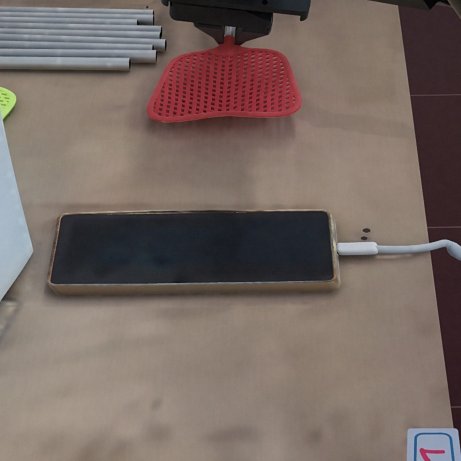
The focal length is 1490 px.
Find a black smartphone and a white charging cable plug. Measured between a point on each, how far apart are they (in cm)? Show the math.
Black smartphone: at (86, 266), depth ≈ 88.7 cm
White charging cable plug: at (341, 250), depth ≈ 90.0 cm
Difference across the image ≈ 15.2 cm
Depth difference = 90.0 − 88.7 = 1.3 cm
Total distance = √(difference across the image² + depth difference²) = √(15.2² + 1.3²) = 15.3 cm
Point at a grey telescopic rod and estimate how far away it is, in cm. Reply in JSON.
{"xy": [85, 63], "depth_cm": 110.7}
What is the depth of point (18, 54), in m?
1.120
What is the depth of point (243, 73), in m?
1.067
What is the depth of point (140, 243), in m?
0.906
